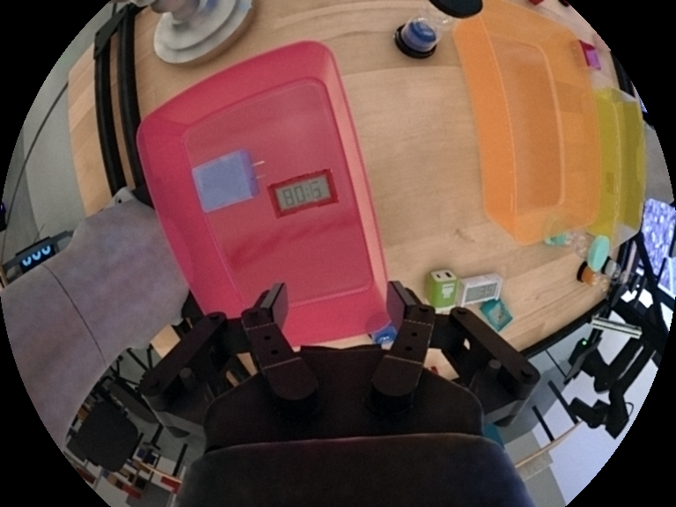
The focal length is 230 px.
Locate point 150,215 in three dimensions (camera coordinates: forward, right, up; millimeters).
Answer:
(188, -196, 40)

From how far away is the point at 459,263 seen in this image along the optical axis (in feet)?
0.870

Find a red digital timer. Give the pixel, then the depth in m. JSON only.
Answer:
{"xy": [324, 193], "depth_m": 0.214}

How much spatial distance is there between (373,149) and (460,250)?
0.157 meters

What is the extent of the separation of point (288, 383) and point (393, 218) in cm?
21.4

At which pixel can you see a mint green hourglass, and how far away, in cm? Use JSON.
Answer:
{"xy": [589, 249], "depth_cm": 16.6}

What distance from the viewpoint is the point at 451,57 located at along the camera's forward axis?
171 mm

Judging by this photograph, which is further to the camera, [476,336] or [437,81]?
[437,81]

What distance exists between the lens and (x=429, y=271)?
0.268 metres

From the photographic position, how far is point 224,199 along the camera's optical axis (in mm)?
200

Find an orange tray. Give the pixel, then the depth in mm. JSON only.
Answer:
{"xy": [532, 105], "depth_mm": 181}

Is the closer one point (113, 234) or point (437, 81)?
point (113, 234)

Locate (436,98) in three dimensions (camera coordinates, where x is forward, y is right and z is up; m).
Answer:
(0.192, 0.102, 0.161)

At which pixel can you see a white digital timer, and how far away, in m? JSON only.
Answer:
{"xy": [470, 290], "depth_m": 0.264}

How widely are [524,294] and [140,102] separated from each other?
61.2cm

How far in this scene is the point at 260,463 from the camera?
0.020m

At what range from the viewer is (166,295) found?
0.193 meters

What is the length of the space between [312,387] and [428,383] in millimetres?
36

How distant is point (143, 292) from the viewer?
15.8cm

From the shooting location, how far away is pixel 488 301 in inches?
11.30

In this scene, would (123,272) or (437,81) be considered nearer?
(123,272)

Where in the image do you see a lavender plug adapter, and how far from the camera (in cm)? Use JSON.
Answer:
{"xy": [217, 181], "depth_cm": 19.3}
